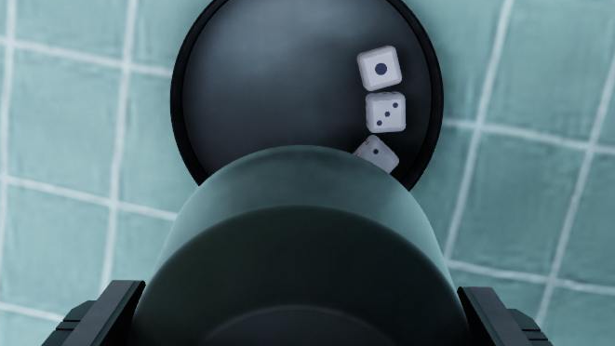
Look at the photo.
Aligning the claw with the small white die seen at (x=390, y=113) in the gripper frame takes 2.7 centimeters right and 4.0 centimeters up.
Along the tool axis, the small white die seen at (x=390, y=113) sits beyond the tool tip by 6.3 centimeters.
